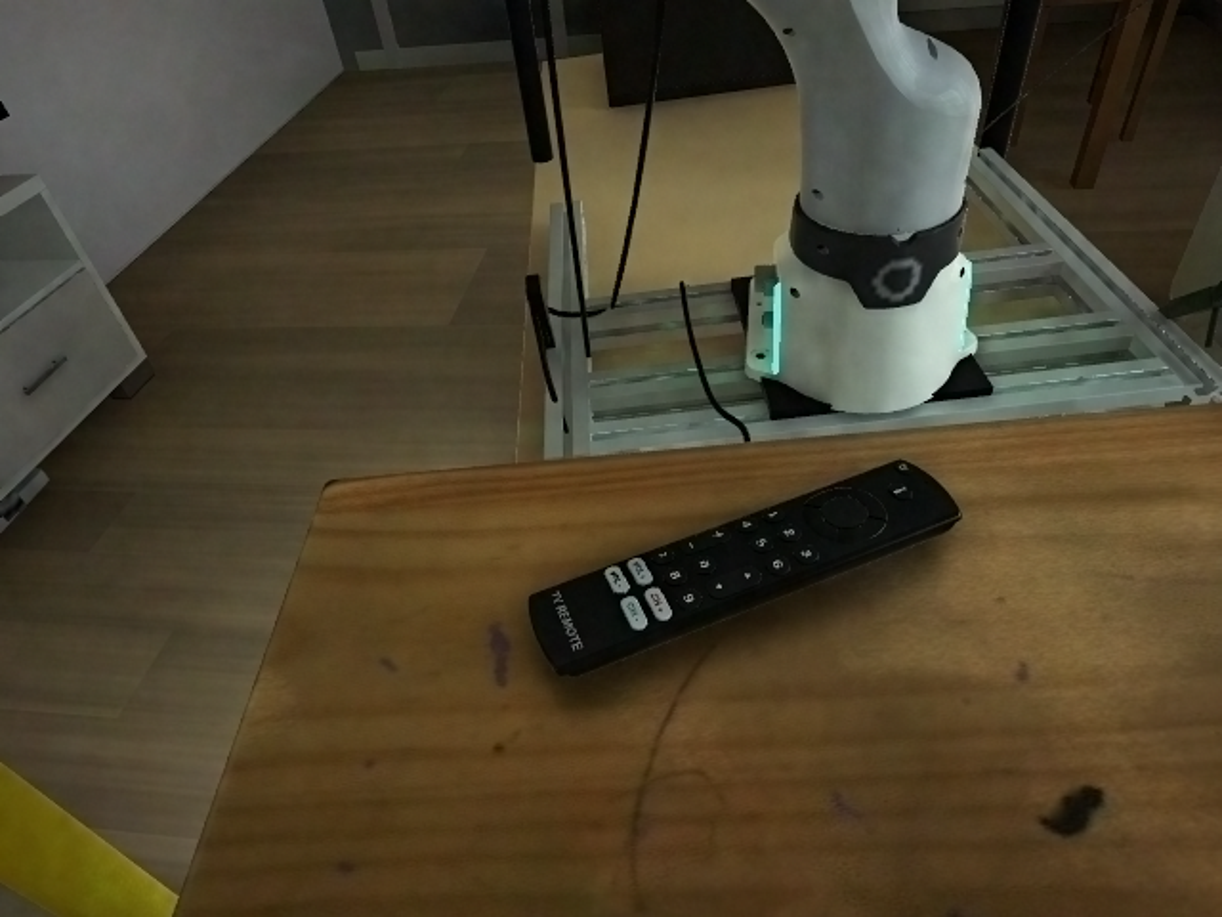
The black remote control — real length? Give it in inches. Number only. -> 6.2
